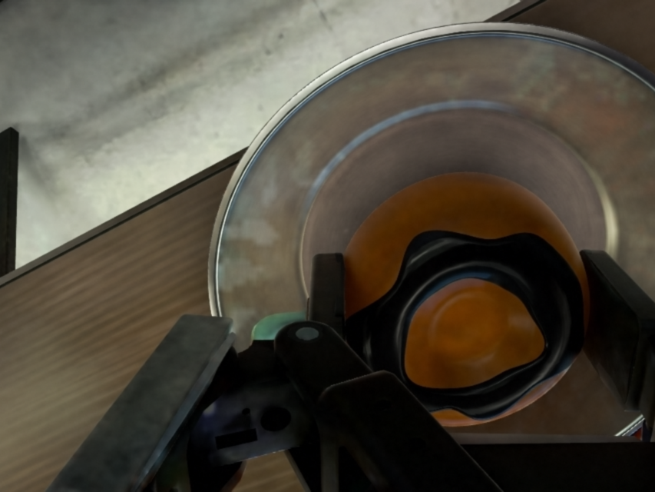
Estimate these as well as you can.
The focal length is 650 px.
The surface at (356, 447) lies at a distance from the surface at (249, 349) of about 0.042 meters.
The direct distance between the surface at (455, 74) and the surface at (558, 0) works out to 0.035 meters.
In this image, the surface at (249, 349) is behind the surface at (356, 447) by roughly 0.036 meters.
